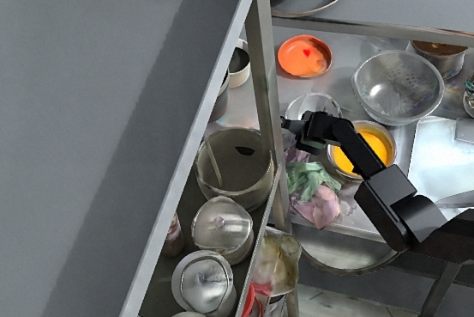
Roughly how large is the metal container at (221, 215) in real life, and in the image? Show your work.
Actual size ~ 12.7 cm
Edge pixels: (196, 213), (253, 244)
Size in the image = sqrt((253 - 196)**2 + (244 - 213)**2) = 65 px
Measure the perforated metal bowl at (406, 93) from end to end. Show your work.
Actual size ~ 23.4 cm
Edge pixels: (360, 104), (435, 67)
Size in the image = sqrt((435 - 360)**2 + (104 - 67)**2) = 84 px
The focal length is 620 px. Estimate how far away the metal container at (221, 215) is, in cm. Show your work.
Depth = focal length * actual size / size in the image = 620 * 12.7 / 65 = 121.1 cm
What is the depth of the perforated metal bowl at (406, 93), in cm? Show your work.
Depth = focal length * actual size / size in the image = 620 * 23.4 / 84 = 172.7 cm
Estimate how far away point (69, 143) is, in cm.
69.6
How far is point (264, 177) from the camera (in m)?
1.18
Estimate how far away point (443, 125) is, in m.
1.64
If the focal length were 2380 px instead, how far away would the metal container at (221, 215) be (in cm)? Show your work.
Depth = focal length * actual size / size in the image = 2380 * 12.7 / 65 = 465.0 cm
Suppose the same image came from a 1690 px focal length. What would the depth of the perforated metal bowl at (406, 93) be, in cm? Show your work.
Depth = focal length * actual size / size in the image = 1690 * 23.4 / 84 = 470.8 cm
